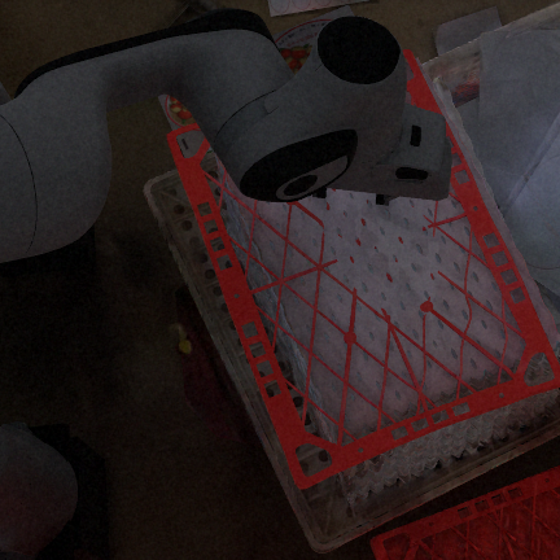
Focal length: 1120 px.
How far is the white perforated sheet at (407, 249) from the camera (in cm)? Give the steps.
True size ≈ 12.1 cm
Edges: (365, 302), (434, 216)
Size in pixels = √((434 - 365)² + (302 - 216)²) = 110 px
Depth = focal length × true size / size in pixels = 1120 × 12.1 / 110 = 123.2 cm
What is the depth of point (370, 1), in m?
1.816
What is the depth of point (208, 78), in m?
0.955
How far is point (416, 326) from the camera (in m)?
1.156
